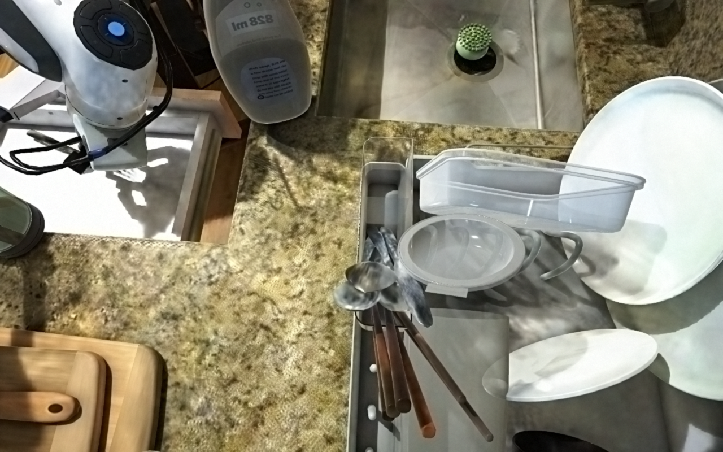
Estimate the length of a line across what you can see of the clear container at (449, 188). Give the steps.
True size ≈ 20.4 cm
Opposite edges: (416, 174), (629, 209)
Size in pixels = √((629 − 416)² + (209 − 174)²) = 216 px
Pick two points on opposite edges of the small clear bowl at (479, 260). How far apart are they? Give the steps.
True size ≈ 9.4 cm
Opposite edges: (397, 245), (523, 263)
Size in pixels = √((523 − 397)² + (263 − 245)²) = 127 px
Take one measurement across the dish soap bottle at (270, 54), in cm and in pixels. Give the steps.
True size ≈ 10.7 cm
Opposite edges: (216, 65), (307, 48)
Size in pixels = √((307 − 216)² + (65 − 48)²) = 93 px
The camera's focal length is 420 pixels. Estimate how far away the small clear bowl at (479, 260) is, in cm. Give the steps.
Distance from the camera = focal length × true size / size in pixels = 420 × 9.4 / 127 = 31.1 cm
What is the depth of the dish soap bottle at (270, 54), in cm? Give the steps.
Distance from the camera = focal length × true size / size in pixels = 420 × 10.7 / 93 = 48.3 cm
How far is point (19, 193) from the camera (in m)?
0.70
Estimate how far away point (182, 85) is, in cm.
115.8
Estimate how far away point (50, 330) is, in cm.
50.7
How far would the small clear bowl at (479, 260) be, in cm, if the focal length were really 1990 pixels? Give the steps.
Distance from the camera = focal length × true size / size in pixels = 1990 × 9.4 / 127 = 147.3 cm
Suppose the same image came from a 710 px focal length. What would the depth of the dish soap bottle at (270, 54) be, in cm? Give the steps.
Distance from the camera = focal length × true size / size in pixels = 710 × 10.7 / 93 = 81.7 cm
